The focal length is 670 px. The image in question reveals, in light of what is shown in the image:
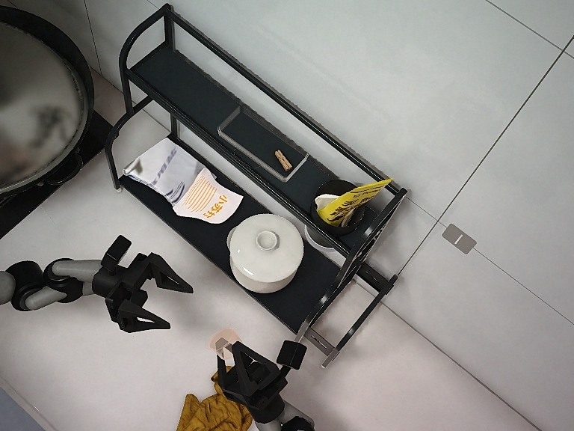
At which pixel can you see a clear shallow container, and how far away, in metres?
[244, 132], 1.107 metres

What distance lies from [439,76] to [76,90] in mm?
748

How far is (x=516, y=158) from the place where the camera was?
812mm

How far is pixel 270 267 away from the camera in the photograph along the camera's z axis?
124.0 centimetres

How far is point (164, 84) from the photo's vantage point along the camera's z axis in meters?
1.134

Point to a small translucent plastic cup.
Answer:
(220, 344)

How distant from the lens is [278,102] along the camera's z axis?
41.11 inches

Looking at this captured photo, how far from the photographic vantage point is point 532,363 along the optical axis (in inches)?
44.60

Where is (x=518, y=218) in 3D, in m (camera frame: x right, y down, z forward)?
(0.305, 0.004, 0.891)

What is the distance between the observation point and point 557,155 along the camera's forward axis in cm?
76.4

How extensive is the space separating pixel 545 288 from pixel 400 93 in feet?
1.155

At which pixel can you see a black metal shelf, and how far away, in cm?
[320, 284], 133.7 cm

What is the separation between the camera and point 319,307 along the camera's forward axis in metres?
1.130

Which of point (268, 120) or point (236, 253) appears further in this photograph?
point (236, 253)

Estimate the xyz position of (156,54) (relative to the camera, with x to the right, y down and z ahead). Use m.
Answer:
(-0.224, -0.277, 1.159)

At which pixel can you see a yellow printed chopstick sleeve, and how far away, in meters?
(342, 203), 0.928 meters

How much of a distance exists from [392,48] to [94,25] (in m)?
0.776

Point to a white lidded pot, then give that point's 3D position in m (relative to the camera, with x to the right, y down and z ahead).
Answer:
(274, 242), at (-0.023, 0.050, 1.245)

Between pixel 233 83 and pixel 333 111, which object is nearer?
pixel 333 111

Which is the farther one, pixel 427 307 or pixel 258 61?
pixel 427 307

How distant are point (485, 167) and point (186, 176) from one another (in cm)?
71.1

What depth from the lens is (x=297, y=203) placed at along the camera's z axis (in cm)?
106.3
